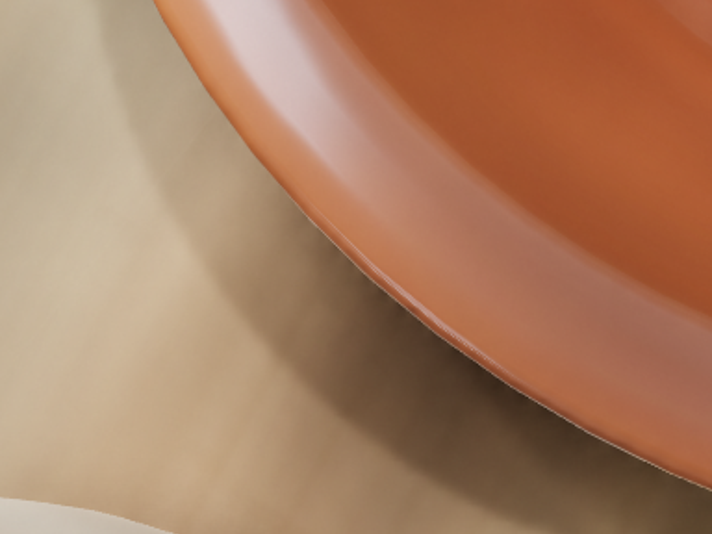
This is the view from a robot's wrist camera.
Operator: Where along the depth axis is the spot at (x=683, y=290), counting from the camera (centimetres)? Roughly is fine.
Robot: 9
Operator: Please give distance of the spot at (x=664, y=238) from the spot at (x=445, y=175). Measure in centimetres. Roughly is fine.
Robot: 2
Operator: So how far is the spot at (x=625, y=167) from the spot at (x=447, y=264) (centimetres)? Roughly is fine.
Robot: 2
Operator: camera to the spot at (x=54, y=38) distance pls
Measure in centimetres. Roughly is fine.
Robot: 15
